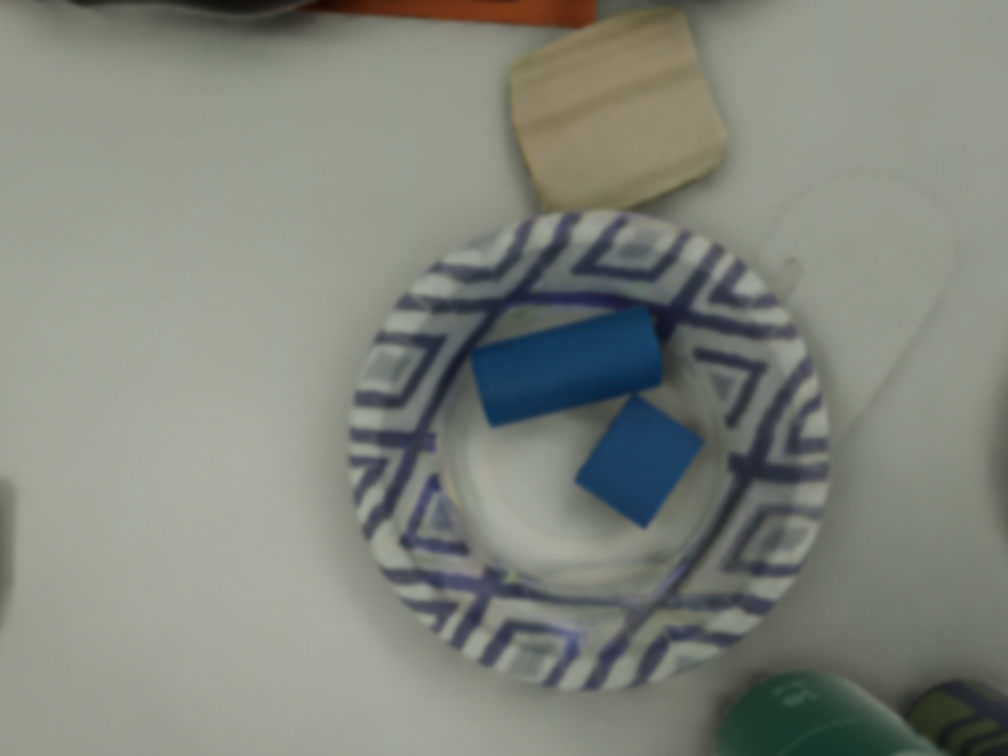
What's the minimum gripper opening that fits around the blue cylinder located at column 607, row 353?

It measures about 0.027 m.

Tell me how long the blue cylinder located at column 607, row 353 is, end to end.

Best guess, 0.059 m.

What's the camera's distance to the blue cylinder located at column 607, row 353?

Roughly 0.206 m.

